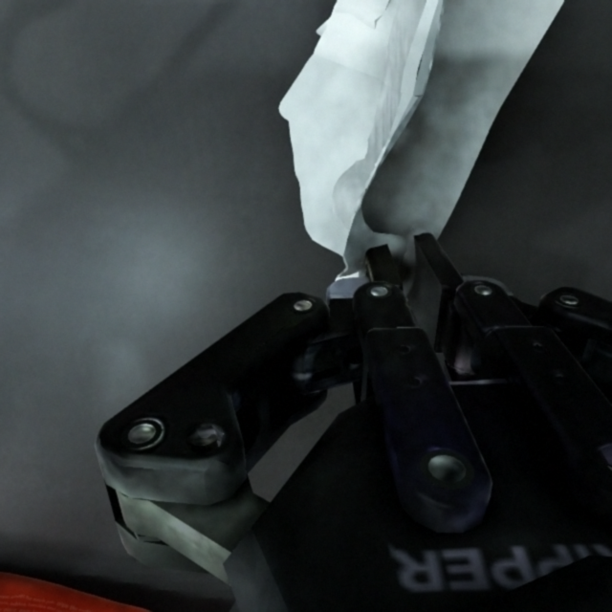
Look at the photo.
closer: the spot at pixel (270, 535) or the spot at pixel (116, 321): the spot at pixel (270, 535)
lens-to-spot at pixel (601, 204) distance: 19.3 cm
the spot at pixel (461, 207) camera depth: 19.4 cm
the spot at pixel (328, 86)/the spot at pixel (6, 379) farther from lens: the spot at pixel (6, 379)
the spot at pixel (548, 240) depth estimate: 20.1 cm
